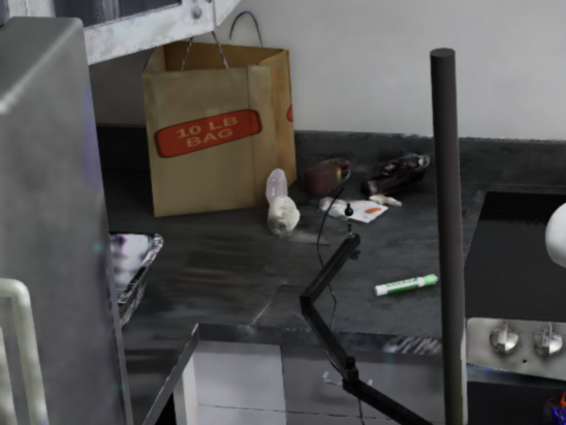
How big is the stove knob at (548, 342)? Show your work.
Physical size ≈ 5.1 cm
Edges: (538, 331), (557, 352)
Apparent size = √((557 - 538)² + (352 - 331)²) = 28 px
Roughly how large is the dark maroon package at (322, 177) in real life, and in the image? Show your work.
Physical size ≈ 11.4 cm
Edges: (303, 189), (349, 162)
Apparent size = √((349 - 303)² + (189 - 162)²) = 53 px
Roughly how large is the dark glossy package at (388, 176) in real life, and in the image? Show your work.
Physical size ≈ 15.3 cm
Edges: (360, 186), (428, 164)
Apparent size = √((428 - 360)² + (186 - 164)²) = 71 px
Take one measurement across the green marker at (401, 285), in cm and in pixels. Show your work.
Physical size ≈ 9.6 cm
Edges: (375, 291), (423, 281)
Apparent size = √((423 - 375)² + (291 - 281)²) = 49 px
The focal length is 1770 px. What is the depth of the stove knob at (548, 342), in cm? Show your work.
Depth = focal length · physical size / apparent size = 1770 · 5.1 / 28 = 322.4 cm
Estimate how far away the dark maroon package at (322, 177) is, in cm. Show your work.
Depth = focal length · physical size / apparent size = 1770 · 11.4 / 53 = 380.7 cm
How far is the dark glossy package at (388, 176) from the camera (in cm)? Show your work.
Depth = focal length · physical size / apparent size = 1770 · 15.3 / 71 = 381.4 cm
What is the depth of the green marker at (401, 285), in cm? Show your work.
Depth = focal length · physical size / apparent size = 1770 · 9.6 / 49 = 346.8 cm
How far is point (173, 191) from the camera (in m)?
3.638
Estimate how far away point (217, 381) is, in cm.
333.1
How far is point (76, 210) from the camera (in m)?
2.219
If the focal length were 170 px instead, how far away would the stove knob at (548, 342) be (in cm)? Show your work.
Depth = focal length · physical size / apparent size = 170 · 5.1 / 28 = 31.0 cm
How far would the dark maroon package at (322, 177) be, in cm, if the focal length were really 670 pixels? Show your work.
Depth = focal length · physical size / apparent size = 670 · 11.4 / 53 = 144.1 cm
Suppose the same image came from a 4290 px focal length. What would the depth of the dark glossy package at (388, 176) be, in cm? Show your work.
Depth = focal length · physical size / apparent size = 4290 · 15.3 / 71 = 924.5 cm
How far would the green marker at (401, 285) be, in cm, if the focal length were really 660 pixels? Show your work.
Depth = focal length · physical size / apparent size = 660 · 9.6 / 49 = 129.3 cm
